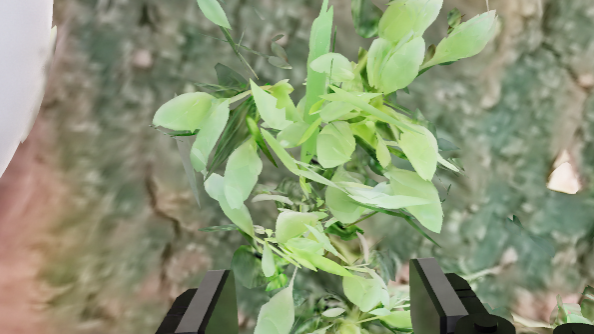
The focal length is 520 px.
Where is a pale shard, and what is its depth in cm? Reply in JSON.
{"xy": [566, 178], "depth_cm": 24.3}
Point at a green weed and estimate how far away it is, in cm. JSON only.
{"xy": [269, 266], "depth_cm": 22.0}
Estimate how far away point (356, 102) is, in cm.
14.3
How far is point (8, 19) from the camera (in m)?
0.136
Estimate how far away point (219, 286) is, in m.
0.137
